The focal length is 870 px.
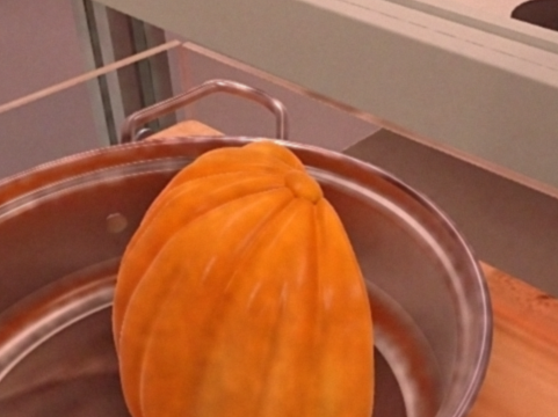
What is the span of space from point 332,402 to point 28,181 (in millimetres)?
80

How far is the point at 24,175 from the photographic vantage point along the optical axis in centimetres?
16.5

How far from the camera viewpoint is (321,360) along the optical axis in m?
0.12

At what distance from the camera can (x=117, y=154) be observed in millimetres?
172

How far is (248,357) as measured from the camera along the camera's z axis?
114mm

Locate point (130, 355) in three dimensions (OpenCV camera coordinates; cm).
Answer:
(-2.1, 2.1, 12.6)

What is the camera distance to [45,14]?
5.628 feet

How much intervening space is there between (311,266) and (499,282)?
7.4 cm

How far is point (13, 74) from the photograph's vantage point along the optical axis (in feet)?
4.90

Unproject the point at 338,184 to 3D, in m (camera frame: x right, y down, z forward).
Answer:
(0.011, -0.005, 0.164)

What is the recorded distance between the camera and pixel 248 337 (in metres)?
0.11

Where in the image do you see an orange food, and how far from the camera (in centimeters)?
(220, 378), 11.5 centimeters

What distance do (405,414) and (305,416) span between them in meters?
0.04

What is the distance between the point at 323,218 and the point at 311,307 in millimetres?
15

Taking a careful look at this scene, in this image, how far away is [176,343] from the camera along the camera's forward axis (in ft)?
0.39
